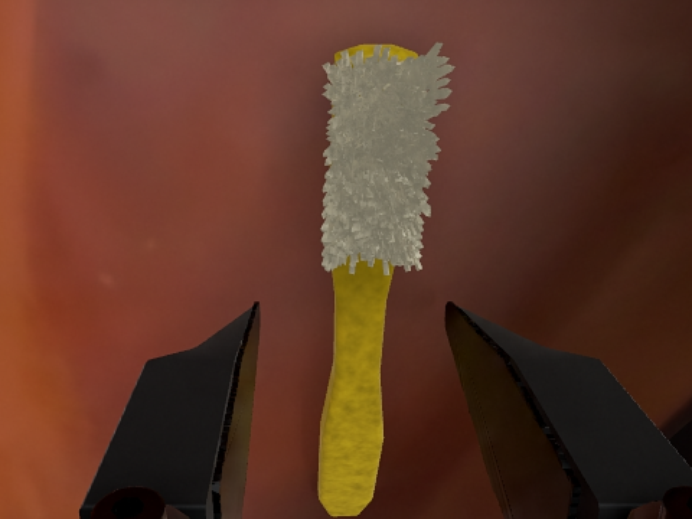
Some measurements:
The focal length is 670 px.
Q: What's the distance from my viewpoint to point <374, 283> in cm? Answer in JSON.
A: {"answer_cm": 11.2}
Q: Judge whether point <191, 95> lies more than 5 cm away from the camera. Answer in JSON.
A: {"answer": true}
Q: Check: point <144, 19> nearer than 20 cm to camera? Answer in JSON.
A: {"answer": true}
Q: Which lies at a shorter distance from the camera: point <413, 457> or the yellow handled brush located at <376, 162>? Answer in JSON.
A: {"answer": "yellow handled brush located at <376, 162>"}
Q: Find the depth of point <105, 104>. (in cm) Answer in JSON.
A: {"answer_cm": 9.5}
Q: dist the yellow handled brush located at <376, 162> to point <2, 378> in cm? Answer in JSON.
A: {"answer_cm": 9.3}
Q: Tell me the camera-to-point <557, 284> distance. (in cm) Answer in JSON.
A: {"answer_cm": 12.3}
